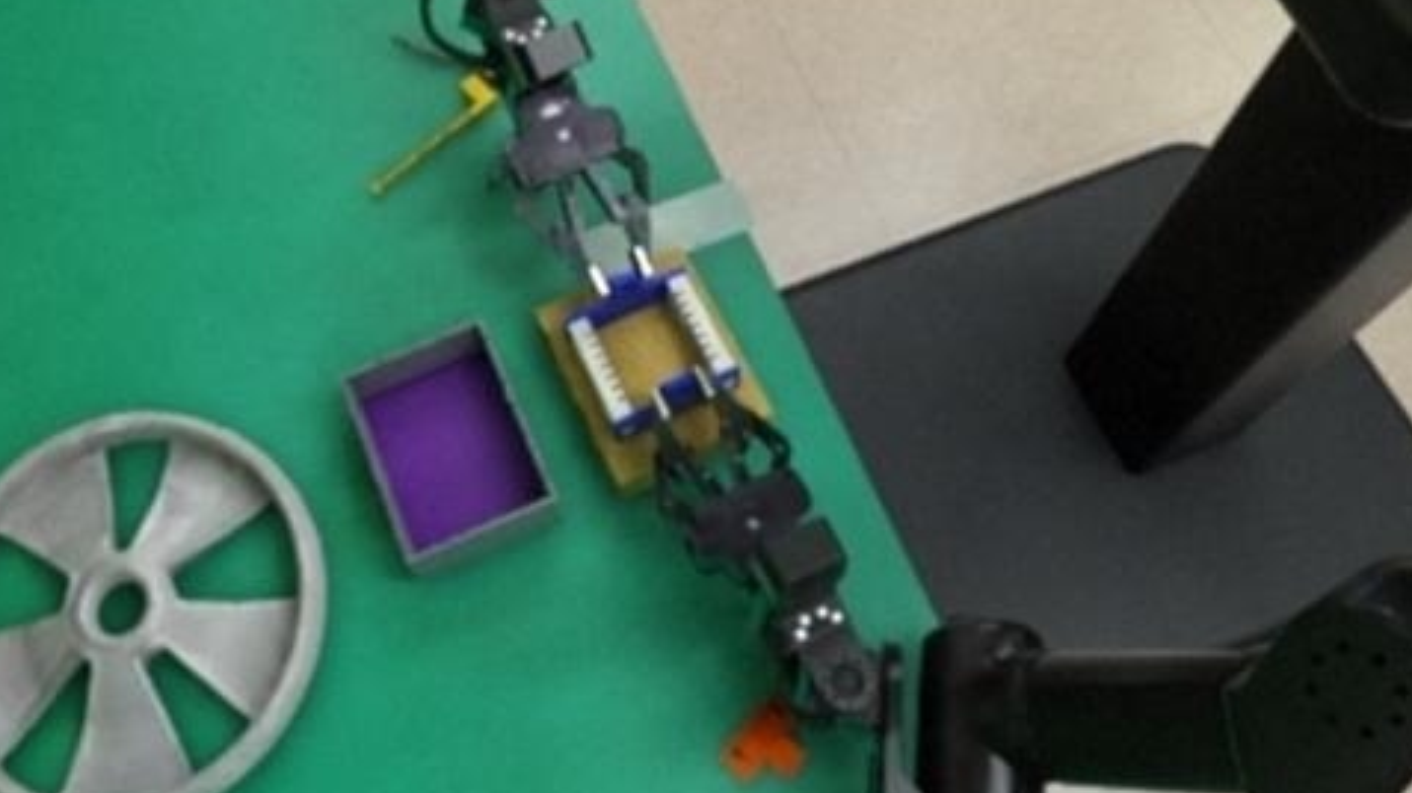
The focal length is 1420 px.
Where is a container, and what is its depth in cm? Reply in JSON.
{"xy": [451, 504], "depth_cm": 106.1}
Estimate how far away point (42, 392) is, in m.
1.139
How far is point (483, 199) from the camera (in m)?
1.179
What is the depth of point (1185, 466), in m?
1.613
